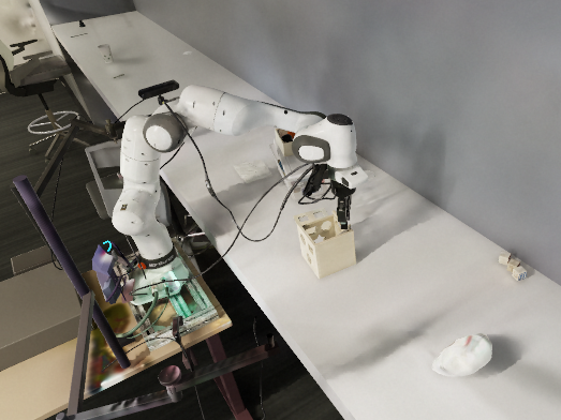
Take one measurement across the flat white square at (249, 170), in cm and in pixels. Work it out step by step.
Actual size ≈ 12.6 cm
Opposite edges: (239, 174), (265, 166)
Size in the image = √((265 - 239)² + (174 - 166)²) = 27 px
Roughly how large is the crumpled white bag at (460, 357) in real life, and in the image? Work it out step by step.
Actual size ≈ 15.4 cm
Opposite edges: (440, 373), (488, 338)
Size in the image = √((488 - 440)² + (373 - 338)²) = 59 px
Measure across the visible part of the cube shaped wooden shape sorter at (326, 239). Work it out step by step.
Actual size ≈ 18.4 cm
Opposite edges: (319, 219), (338, 270)
Size in the image = √((338 - 319)² + (270 - 219)²) = 54 px
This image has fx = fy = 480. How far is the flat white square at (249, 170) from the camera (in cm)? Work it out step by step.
Distance = focal length · actual size / size in the image = 480 · 12.6 / 27 = 224.0 cm
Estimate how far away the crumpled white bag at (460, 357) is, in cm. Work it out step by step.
Distance = focal length · actual size / size in the image = 480 · 15.4 / 59 = 125.3 cm
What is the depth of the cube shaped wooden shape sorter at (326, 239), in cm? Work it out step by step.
Distance = focal length · actual size / size in the image = 480 · 18.4 / 54 = 163.6 cm
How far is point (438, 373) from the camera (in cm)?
125.8
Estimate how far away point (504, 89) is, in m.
1.324
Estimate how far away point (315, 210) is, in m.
1.854
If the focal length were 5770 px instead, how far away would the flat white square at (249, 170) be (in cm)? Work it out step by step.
Distance = focal length · actual size / size in the image = 5770 · 12.6 / 27 = 2692.7 cm
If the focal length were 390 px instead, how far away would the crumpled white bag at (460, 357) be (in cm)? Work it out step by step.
Distance = focal length · actual size / size in the image = 390 · 15.4 / 59 = 101.8 cm
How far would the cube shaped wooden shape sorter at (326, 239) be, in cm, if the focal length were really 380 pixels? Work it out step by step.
Distance = focal length · actual size / size in the image = 380 · 18.4 / 54 = 129.5 cm
